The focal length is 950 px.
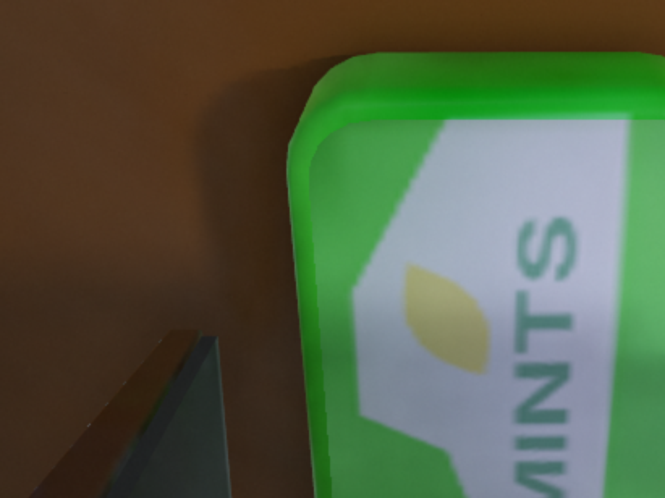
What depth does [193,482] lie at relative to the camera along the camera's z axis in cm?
11.0

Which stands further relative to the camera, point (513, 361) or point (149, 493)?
point (513, 361)

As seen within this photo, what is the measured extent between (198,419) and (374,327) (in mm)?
23

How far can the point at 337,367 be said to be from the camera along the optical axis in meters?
0.121

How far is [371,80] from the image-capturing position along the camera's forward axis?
0.109 metres

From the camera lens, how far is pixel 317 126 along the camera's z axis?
0.107 m

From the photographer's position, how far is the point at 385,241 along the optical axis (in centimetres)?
11.2

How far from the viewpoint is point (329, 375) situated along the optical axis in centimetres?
12.2

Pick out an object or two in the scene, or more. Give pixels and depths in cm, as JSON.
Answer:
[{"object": "green rounded rectangular block", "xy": [552, 396], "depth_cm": 11.9}]

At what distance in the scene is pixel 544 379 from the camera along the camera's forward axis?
118 mm

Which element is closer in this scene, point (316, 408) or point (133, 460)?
point (133, 460)

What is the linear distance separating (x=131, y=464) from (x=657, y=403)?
2.57 inches

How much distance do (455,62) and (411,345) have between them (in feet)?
0.115

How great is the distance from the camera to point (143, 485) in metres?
0.092

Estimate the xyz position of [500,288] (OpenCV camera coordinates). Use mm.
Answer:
(20, 5, 113)

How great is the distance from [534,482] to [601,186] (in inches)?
1.72

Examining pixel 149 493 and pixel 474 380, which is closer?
pixel 149 493

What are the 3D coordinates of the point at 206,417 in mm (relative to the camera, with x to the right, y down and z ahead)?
(-15, 20, 116)
